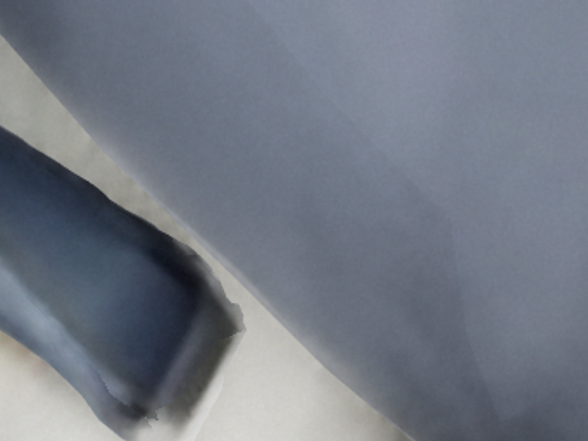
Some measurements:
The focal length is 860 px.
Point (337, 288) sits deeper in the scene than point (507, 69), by 33 millimetres.
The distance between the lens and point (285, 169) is 116 millimetres.
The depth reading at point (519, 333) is 116 millimetres.
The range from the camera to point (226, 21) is 106 millimetres.
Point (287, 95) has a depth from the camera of 108 millimetres.
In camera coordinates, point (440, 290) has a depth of 116 millimetres.
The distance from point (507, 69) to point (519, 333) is 38 millimetres.
